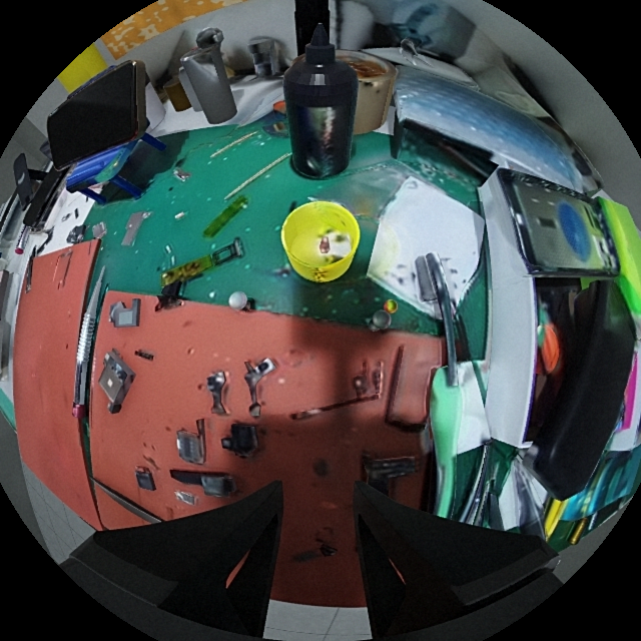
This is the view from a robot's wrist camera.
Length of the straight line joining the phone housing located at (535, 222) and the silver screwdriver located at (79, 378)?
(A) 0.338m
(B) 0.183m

(A)

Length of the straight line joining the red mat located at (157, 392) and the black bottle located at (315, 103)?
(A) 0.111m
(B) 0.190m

(B)

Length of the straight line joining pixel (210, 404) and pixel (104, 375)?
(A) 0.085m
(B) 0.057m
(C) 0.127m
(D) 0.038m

(A)

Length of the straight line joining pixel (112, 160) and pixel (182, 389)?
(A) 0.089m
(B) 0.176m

(B)

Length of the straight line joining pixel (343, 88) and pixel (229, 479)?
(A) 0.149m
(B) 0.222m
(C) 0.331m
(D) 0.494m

(B)

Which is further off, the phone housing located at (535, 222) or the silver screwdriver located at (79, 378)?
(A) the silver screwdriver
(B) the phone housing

(A)

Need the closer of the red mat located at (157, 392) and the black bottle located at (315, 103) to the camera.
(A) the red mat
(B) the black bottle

(B)

